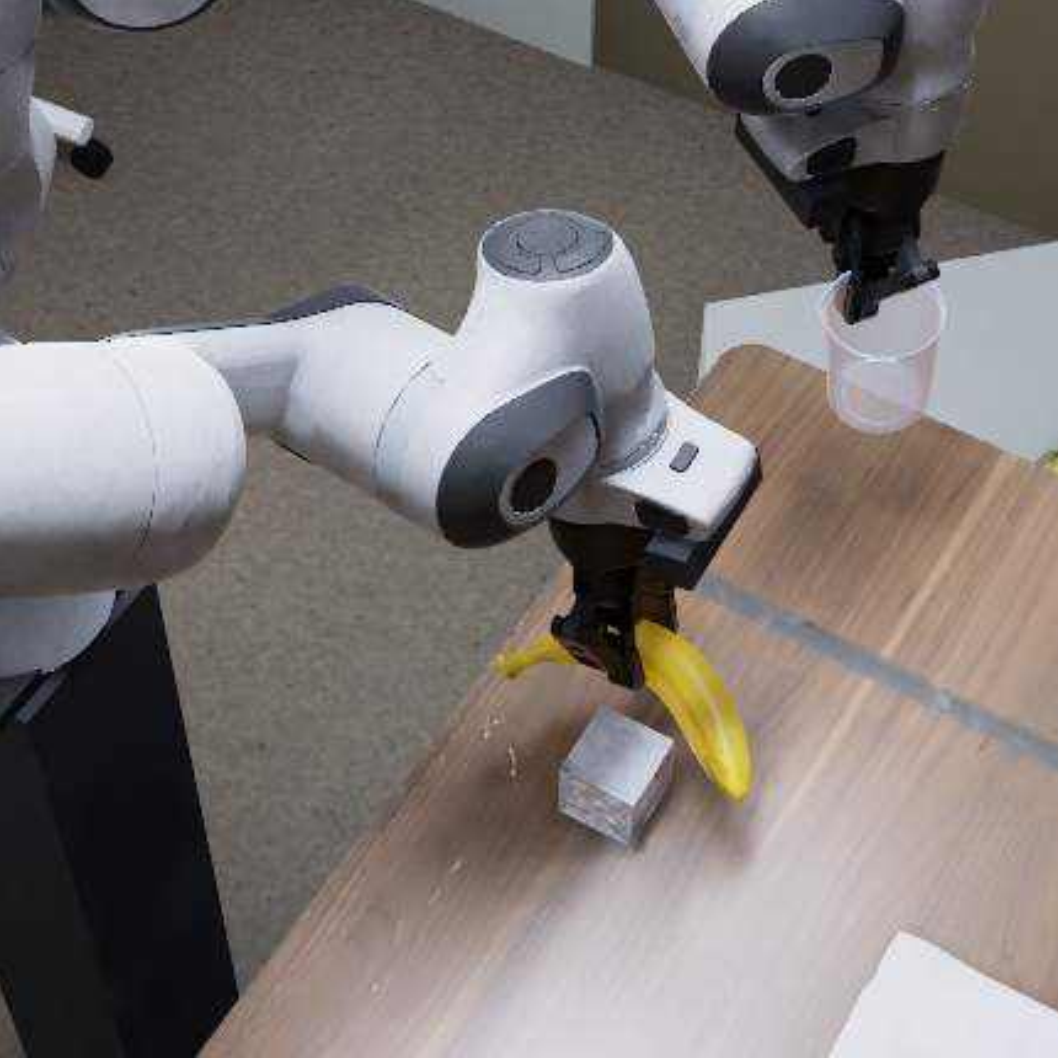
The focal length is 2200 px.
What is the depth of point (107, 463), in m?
0.905
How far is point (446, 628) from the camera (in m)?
2.538
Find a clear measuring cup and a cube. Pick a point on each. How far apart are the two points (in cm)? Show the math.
Clear measuring cup: at (872, 370), depth ~ 139.9 cm
Cube: at (633, 773), depth ~ 134.6 cm
Difference in the image plane ~ 29.2 cm
Depth difference = 139.9 - 134.6 = 5.3 cm
Total distance = sqrt(difference in the image plane**2 + depth difference**2) = sqrt(29.2**2 + 5.3**2) = 29.7 cm
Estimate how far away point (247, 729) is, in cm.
245.4
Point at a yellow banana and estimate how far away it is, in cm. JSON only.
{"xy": [663, 668], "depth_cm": 134.8}
